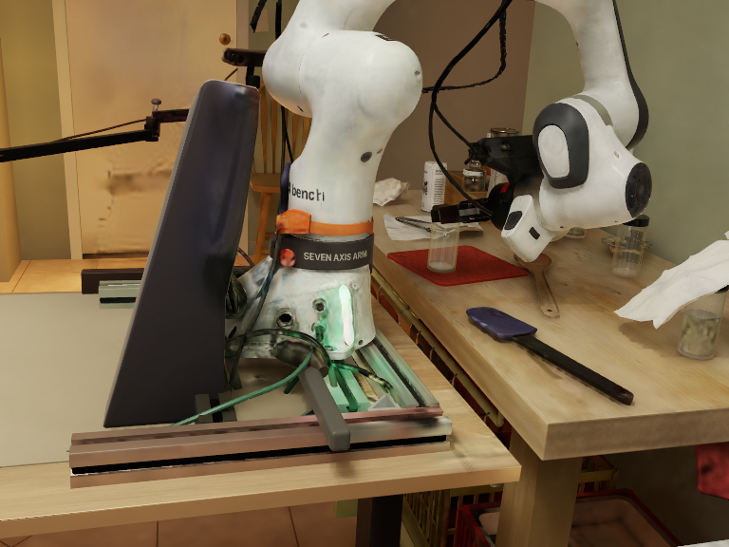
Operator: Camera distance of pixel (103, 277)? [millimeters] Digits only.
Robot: 1192
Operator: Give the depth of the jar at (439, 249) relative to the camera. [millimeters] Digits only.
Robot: 1211
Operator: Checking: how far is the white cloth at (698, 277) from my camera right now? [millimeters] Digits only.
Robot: 931
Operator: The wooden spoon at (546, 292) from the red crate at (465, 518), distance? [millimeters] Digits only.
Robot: 421
